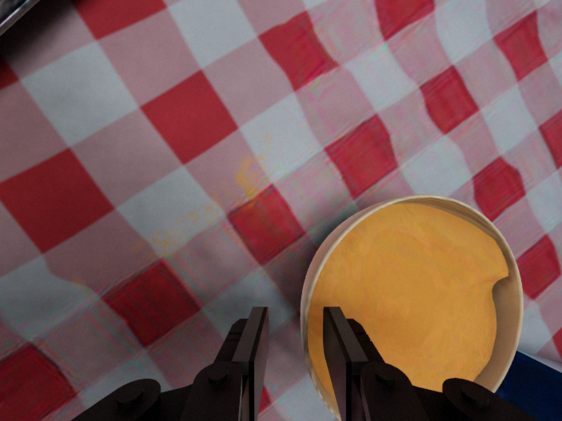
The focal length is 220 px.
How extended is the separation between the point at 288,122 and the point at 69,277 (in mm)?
162

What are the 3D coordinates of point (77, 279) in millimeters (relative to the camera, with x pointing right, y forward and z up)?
(-118, 137, -40)

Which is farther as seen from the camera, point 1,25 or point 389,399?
point 1,25

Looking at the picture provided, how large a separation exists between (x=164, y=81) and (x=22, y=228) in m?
0.116

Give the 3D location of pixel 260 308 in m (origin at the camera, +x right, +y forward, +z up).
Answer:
(-0.008, 0.097, -0.042)

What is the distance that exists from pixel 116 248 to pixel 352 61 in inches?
7.82

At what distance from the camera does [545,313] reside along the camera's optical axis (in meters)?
0.190

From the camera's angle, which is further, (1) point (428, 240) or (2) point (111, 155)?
(2) point (111, 155)

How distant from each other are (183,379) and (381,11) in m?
0.287

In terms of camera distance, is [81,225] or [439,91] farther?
[439,91]

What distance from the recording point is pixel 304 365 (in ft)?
0.523

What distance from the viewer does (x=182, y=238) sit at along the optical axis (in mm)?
144

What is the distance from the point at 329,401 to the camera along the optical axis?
0.332 feet

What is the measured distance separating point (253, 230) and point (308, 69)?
0.117 m

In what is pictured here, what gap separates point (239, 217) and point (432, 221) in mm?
113

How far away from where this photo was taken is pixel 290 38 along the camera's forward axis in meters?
0.149

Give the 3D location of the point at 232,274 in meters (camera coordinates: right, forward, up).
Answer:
(-0.031, 0.150, -0.042)

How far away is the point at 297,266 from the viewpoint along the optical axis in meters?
0.156

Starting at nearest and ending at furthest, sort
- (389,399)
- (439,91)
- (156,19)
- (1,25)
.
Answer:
(389,399), (1,25), (156,19), (439,91)

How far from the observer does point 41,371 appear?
136 millimetres

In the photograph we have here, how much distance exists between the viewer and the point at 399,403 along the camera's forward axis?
50 millimetres

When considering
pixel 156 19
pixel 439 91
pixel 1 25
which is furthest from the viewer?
pixel 439 91

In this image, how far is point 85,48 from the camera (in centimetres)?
13.3
